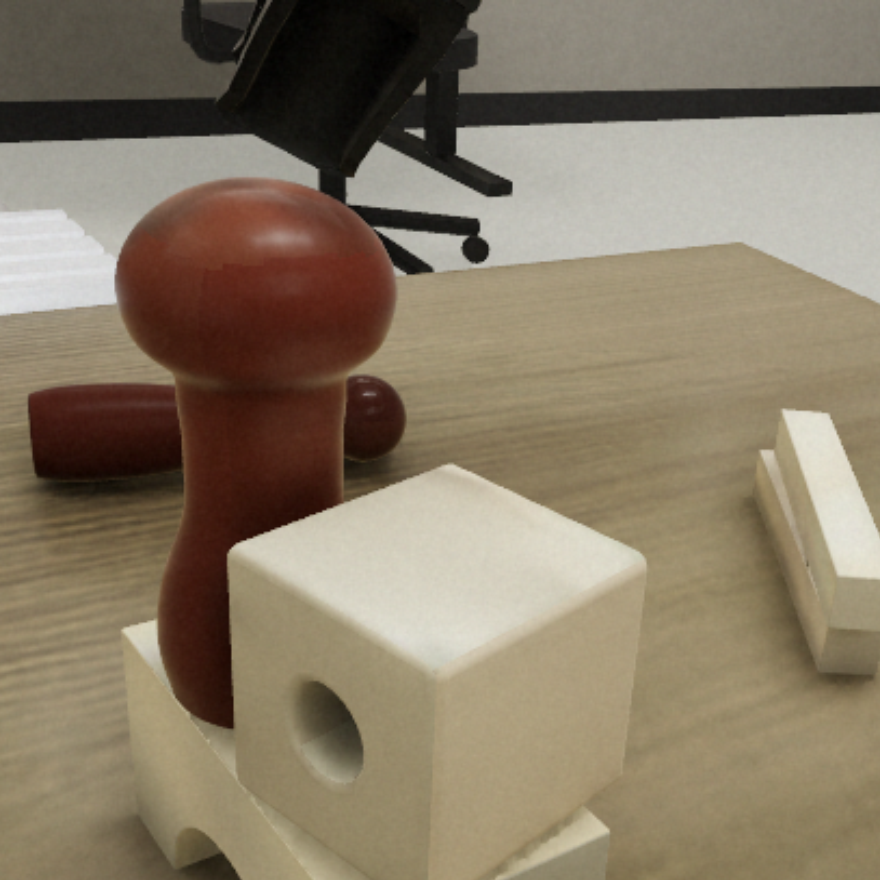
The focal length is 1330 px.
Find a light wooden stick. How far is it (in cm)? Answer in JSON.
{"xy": [844, 647], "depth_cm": 22.2}
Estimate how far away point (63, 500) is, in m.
0.252
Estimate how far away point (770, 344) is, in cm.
37.2
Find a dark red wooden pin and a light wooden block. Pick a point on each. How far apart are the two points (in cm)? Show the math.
Dark red wooden pin: at (245, 368), depth ≈ 12.6 cm
Light wooden block: at (504, 654), depth ≈ 11.9 cm
Gap across the image ≈ 3.6 cm
Depth gap = 12.6 - 11.9 = 0.7 cm
Distance = √(gap across the image² + depth gap²) = √(3.6² + 0.7²) = 3.7 cm
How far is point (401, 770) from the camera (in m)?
0.119
